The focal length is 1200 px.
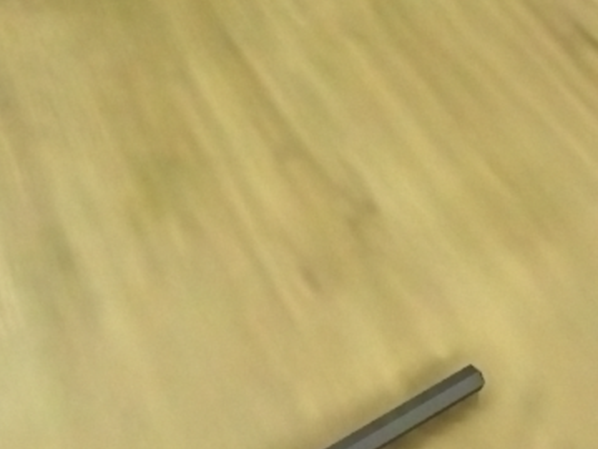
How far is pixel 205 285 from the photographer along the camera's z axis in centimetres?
27.4

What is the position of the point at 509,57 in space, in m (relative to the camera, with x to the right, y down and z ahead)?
(0.056, -0.044, 0.318)

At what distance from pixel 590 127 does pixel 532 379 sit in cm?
7.6

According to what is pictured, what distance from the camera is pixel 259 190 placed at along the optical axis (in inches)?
11.47

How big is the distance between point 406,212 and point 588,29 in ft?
0.268

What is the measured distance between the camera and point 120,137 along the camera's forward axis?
0.997 ft

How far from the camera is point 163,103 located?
0.311 metres

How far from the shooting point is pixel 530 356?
0.854 ft

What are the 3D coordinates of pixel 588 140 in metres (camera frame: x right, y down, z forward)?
(0.072, -0.021, 0.298)

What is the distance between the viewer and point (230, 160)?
0.977ft

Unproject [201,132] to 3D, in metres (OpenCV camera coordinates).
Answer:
(-0.025, -0.023, 0.304)

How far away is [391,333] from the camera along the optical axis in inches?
10.43

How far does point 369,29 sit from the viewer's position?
0.326m

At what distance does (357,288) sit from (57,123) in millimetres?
93

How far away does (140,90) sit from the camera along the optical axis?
314 millimetres
